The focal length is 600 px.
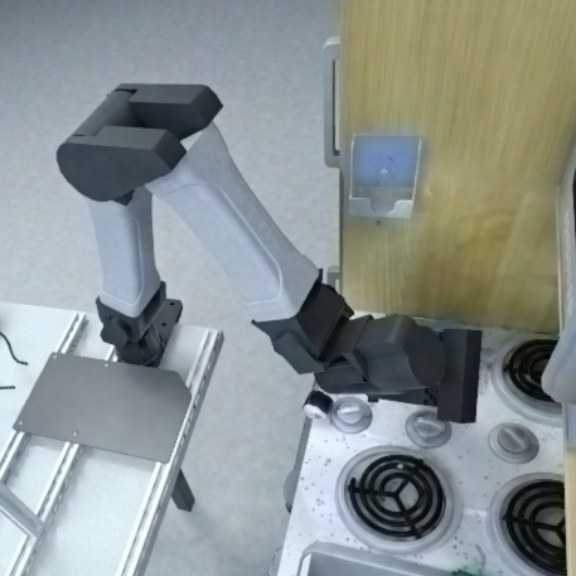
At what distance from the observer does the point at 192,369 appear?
78.9cm

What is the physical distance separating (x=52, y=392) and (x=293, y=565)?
0.387 meters

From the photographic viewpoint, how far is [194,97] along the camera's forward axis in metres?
0.498

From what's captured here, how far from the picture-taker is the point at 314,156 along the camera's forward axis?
219.1 centimetres

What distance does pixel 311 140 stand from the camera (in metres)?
2.256

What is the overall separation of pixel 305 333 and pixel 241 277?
80 millimetres

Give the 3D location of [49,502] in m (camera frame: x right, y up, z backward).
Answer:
(-0.290, -0.262, -0.666)

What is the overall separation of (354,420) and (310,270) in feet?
0.943

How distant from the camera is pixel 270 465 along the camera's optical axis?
55.42 inches

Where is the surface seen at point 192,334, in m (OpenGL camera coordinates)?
(-0.142, -0.070, -0.856)

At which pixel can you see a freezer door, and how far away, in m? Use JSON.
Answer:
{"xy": [330, 153], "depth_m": 0.796}

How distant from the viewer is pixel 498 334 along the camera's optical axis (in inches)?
34.87

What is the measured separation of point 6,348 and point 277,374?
0.839 meters

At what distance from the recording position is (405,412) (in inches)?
31.86

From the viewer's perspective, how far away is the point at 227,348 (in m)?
1.651
